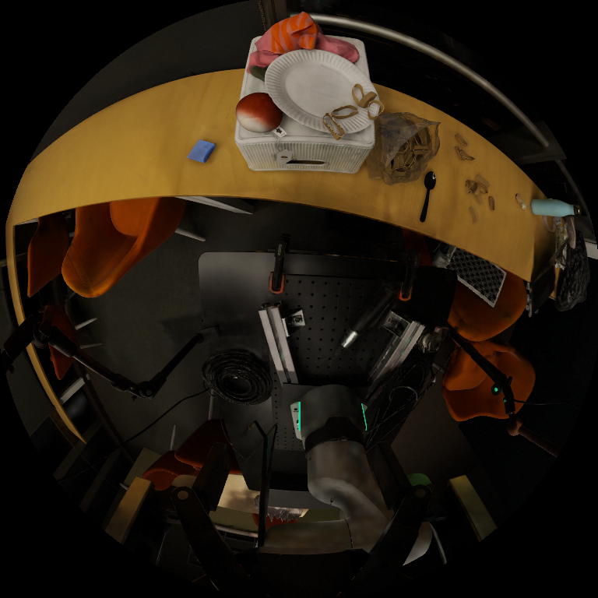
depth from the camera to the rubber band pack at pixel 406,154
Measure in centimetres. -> about 32.0 cm
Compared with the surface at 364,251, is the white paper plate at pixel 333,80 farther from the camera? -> nope
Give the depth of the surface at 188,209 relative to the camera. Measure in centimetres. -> about 115.6 cm
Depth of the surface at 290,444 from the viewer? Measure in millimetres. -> about 577 mm
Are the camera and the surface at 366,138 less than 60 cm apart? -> yep
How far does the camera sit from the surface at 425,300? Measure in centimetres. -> about 42.2 cm
